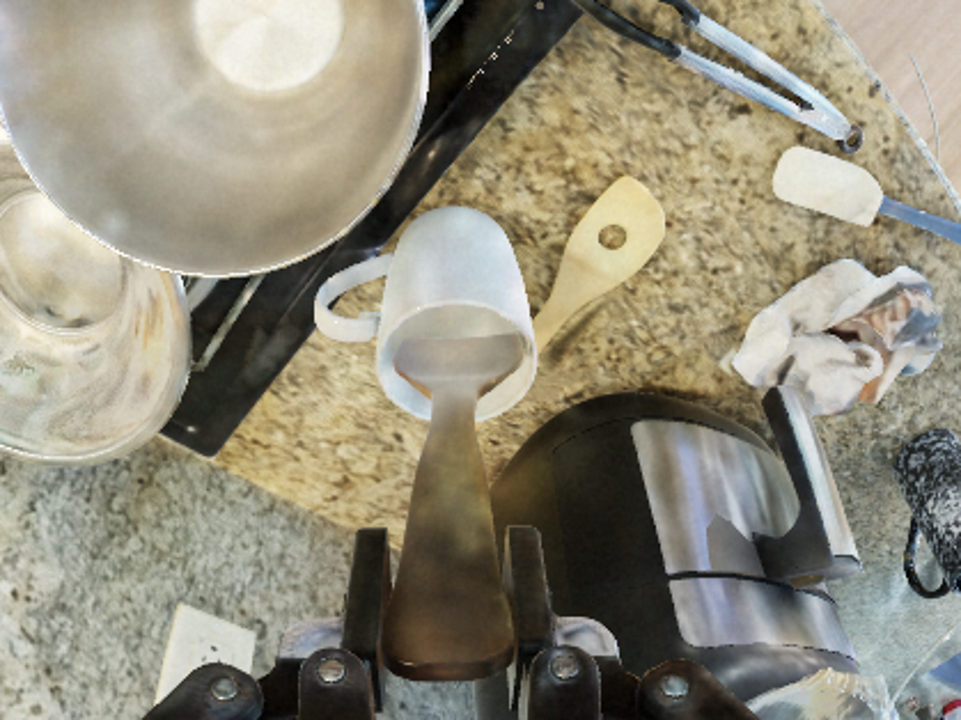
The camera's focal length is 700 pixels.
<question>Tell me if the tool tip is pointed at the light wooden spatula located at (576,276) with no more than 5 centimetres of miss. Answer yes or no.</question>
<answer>no</answer>
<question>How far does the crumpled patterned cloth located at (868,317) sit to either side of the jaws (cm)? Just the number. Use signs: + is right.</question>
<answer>+32.1</answer>
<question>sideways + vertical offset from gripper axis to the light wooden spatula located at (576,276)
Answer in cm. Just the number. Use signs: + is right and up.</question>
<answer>[+9.5, -5.3]</answer>
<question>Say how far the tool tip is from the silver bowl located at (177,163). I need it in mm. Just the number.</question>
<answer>281</answer>
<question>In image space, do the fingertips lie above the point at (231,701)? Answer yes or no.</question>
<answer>yes</answer>
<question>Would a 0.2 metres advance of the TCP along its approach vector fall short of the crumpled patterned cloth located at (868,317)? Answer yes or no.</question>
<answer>yes</answer>
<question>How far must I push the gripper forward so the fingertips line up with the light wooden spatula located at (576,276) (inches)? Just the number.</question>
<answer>13.5</answer>
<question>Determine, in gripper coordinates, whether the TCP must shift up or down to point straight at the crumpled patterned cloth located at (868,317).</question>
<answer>down</answer>
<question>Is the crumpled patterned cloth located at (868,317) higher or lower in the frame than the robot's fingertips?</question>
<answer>higher</answer>
